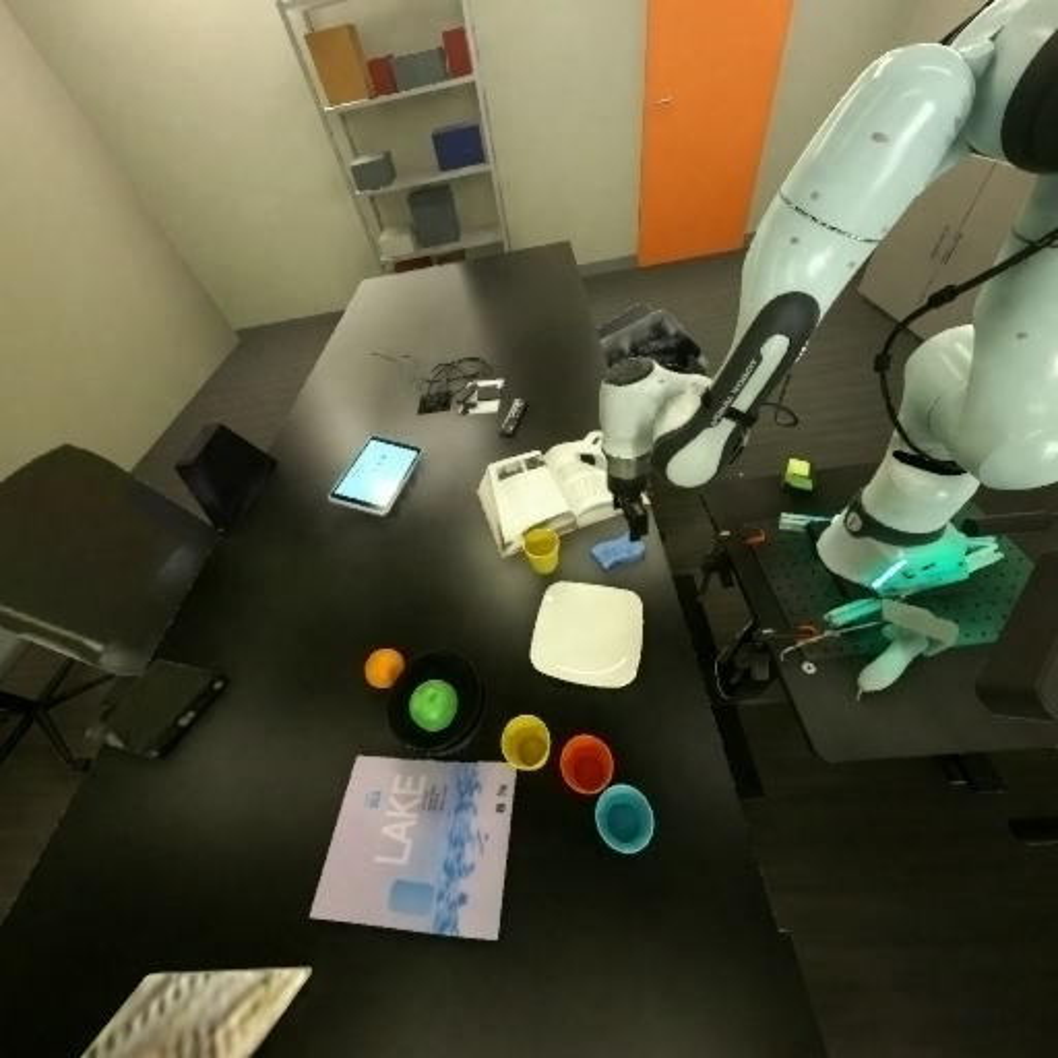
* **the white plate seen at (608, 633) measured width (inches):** 8.4
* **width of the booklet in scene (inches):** 11.3
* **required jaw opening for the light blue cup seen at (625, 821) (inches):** 3.2
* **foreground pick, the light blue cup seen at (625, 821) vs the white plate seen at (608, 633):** light blue cup
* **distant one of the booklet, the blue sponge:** blue sponge
